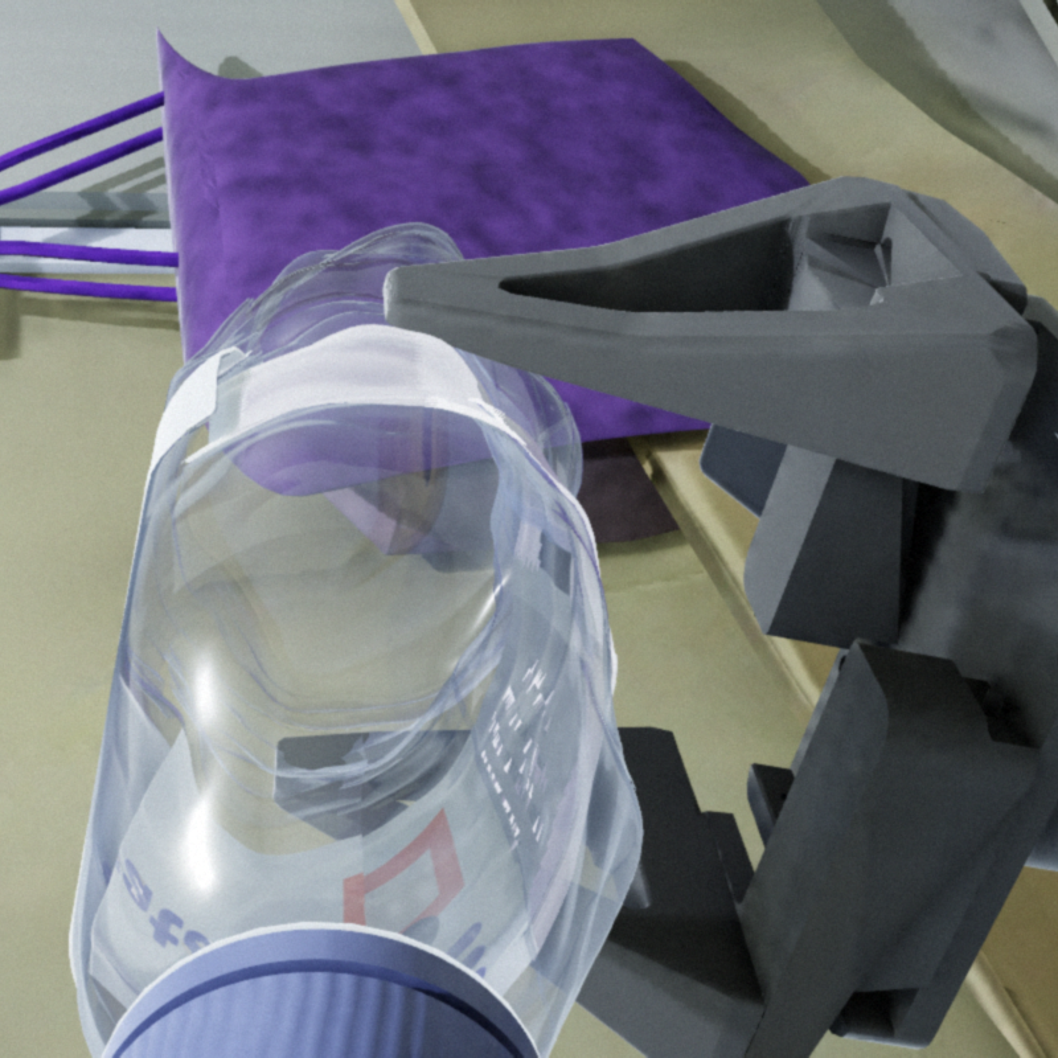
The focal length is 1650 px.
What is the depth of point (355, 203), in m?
1.033
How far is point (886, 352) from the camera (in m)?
0.196
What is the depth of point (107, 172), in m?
1.190
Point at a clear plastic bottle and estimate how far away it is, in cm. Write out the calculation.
Location: (357, 463)
Edges: (119, 640), (612, 640)
Span in pixels = 612 − 119 = 493 px
True span ≈ 4.3 cm
Distance from the camera = focal length × true span / span in pixels = 1650 × 4.3 / 493 = 14.4 cm
